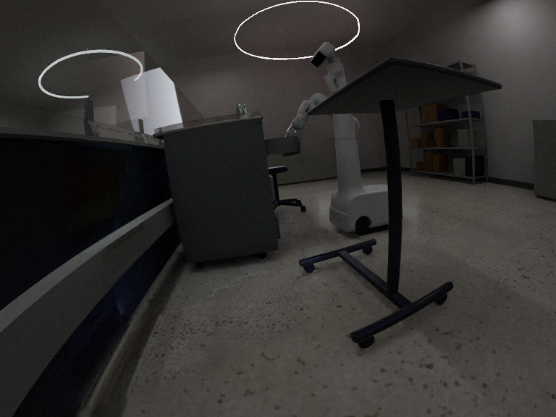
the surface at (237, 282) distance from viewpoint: 4.0 feet.
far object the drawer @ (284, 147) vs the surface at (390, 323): The drawer @ (284, 147).
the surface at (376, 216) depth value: 5.3 feet.
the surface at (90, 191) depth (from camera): 2.4 feet.
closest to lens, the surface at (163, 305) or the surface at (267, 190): The surface at (163, 305).
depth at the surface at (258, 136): 4.2 feet.
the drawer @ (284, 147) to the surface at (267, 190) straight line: 0.9 feet.
